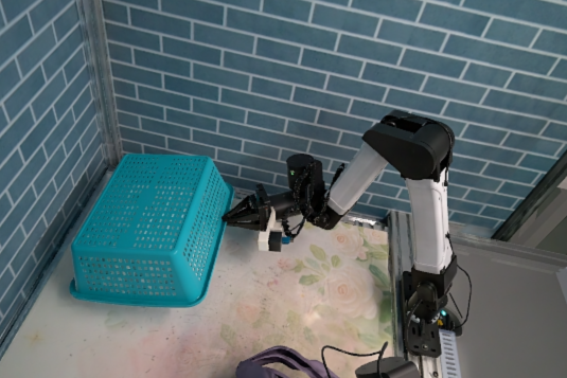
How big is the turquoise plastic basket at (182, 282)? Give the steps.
Physical size: about 26.7 cm
Opposite edges: (81, 226), (223, 233)
Apparent size = sqrt((223 - 81)^2 + (233 - 226)^2) = 142 px
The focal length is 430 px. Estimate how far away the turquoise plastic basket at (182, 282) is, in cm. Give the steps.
Depth = focal length * physical size / apparent size = 430 * 26.7 / 142 = 80.9 cm
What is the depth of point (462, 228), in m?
1.14
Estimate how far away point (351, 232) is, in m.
1.05
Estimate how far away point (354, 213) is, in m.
1.15
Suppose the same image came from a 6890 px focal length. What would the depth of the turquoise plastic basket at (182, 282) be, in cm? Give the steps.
Depth = focal length * physical size / apparent size = 6890 * 26.7 / 142 = 1295.5 cm
